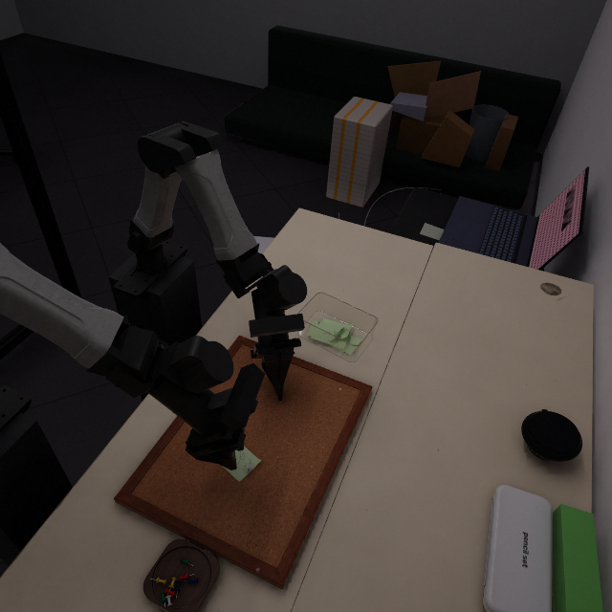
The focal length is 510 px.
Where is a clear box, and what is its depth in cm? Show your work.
Pixel: (348, 314)
Edge pixels: (301, 308), (370, 343)
Apparent size = sqrt((370 - 301)^2 + (343 - 308)^2) = 77 px
True size ≈ 16.2 cm
Depth = focal length * true size / apparent size = 510 * 16.2 / 77 = 107.3 cm
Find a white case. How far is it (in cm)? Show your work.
Pixel: (528, 534)
Edge pixels: (487, 548), (552, 549)
Apparent size = sqrt((552 - 487)^2 + (549 - 548)^2) = 65 px
True size ≈ 9.7 cm
Depth = focal length * true size / apparent size = 510 * 9.7 / 65 = 76.1 cm
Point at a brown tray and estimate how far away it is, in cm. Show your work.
Pixel: (209, 564)
Edge pixels: (155, 563), (209, 594)
Apparent size = sqrt((209 - 155)^2 + (594 - 563)^2) = 62 px
True size ≈ 9.2 cm
Depth = focal length * true size / apparent size = 510 * 9.2 / 62 = 75.7 cm
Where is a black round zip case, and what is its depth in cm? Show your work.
Pixel: (545, 426)
Edge pixels: (533, 454), (568, 419)
Apparent size = sqrt((568 - 533)^2 + (454 - 419)^2) = 49 px
True size ≈ 9.0 cm
Depth = focal length * true size / apparent size = 510 * 9.0 / 49 = 93.7 cm
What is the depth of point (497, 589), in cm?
72.6
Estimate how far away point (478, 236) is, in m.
1.674
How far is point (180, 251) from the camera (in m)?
1.233
